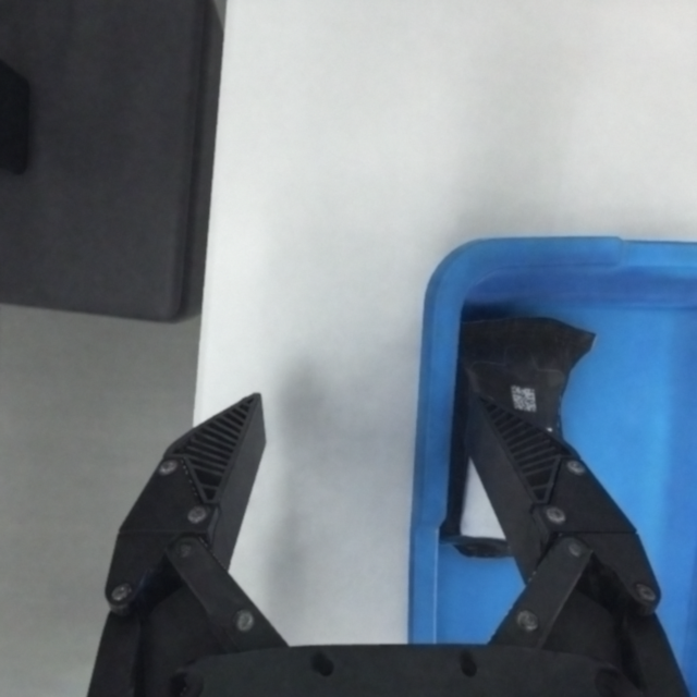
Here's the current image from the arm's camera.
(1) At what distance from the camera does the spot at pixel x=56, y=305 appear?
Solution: about 68.2 centimetres
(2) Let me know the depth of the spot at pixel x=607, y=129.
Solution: about 23.2 centimetres
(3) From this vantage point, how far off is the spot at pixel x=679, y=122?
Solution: about 23.6 centimetres
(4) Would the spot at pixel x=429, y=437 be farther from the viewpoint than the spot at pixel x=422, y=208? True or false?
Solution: false
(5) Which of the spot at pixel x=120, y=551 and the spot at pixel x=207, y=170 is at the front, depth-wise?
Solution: the spot at pixel x=120, y=551
